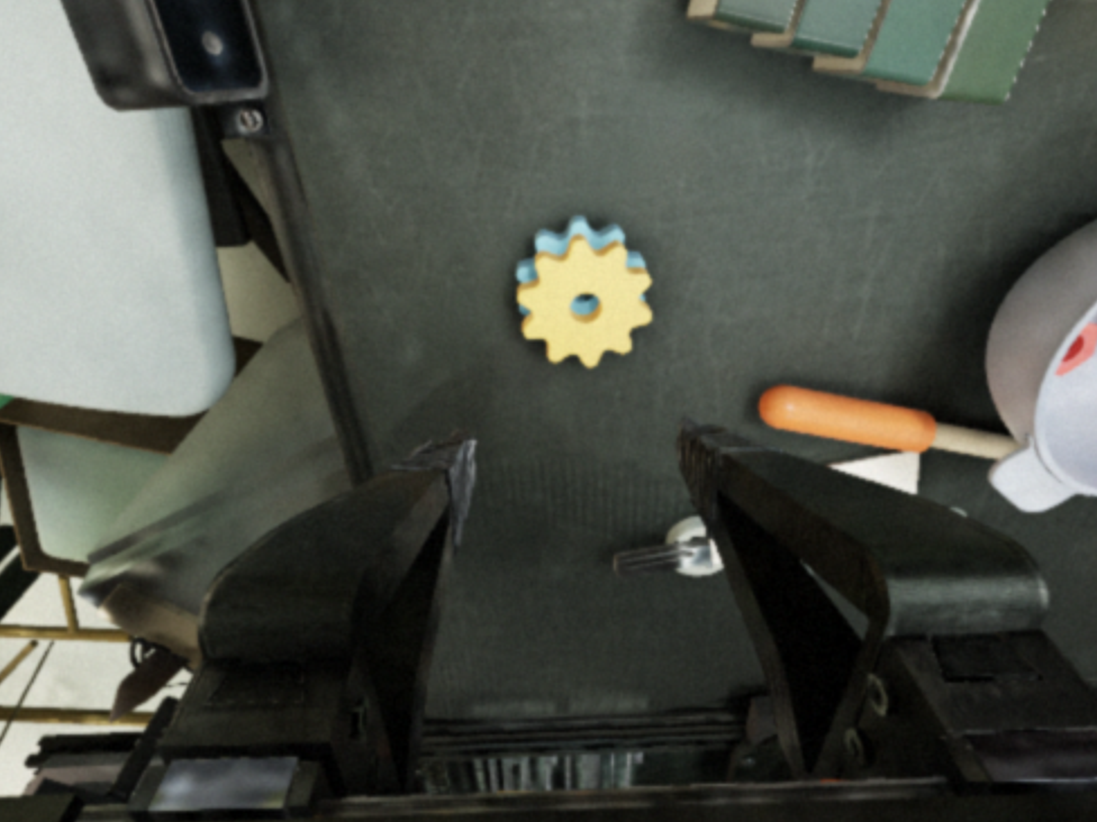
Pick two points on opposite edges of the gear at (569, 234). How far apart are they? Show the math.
Real size ≈ 3.3 cm
Endpoints: (535, 240), (620, 227)
Apparent size = √((620 − 535)² + (240 − 227)²) = 86 px
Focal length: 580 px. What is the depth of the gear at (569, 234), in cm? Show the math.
Distance = focal length × real size ÷ apparent size = 580 × 3.3 ÷ 86 = 22.3 cm
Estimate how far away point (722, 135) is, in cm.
21.4
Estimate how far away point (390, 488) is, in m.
0.108
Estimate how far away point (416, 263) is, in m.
0.237
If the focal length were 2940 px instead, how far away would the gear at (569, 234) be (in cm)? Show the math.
Distance = focal length × real size ÷ apparent size = 2940 × 3.3 ÷ 86 = 112.8 cm
